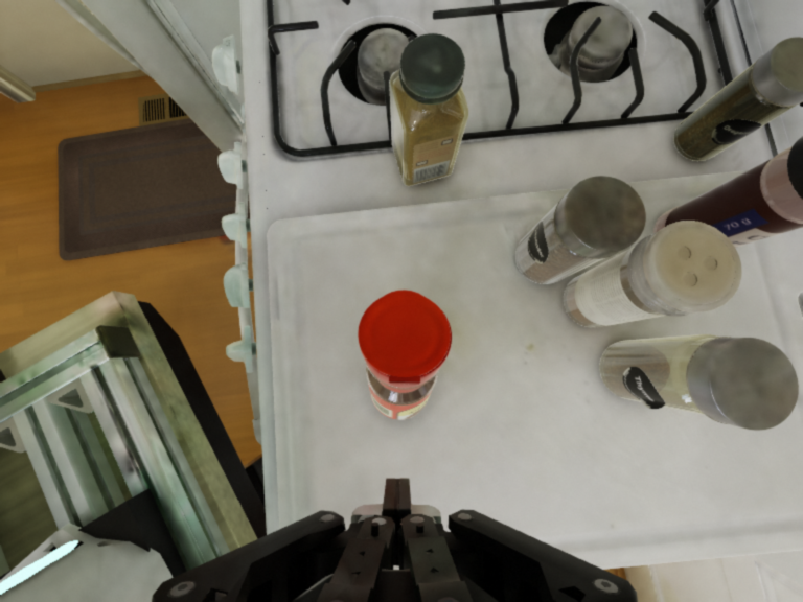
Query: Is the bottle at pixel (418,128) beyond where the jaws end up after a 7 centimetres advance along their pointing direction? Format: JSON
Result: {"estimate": false}
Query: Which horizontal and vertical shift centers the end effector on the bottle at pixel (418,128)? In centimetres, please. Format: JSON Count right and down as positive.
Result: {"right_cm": 1.4, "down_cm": -23.1}
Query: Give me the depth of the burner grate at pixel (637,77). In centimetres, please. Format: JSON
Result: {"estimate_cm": 31.2}
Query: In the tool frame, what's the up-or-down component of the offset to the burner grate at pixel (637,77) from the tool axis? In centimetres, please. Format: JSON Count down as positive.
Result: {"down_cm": -32.0}
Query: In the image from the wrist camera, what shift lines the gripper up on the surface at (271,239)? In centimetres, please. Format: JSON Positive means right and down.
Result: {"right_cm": -10.7, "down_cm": -16.5}
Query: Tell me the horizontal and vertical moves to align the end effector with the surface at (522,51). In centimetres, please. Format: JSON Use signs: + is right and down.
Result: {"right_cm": 13.5, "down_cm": -39.8}
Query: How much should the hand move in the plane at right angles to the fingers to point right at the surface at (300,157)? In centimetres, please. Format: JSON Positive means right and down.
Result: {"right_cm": -10.0, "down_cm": -26.5}
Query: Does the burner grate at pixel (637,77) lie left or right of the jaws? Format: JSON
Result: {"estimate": "right"}
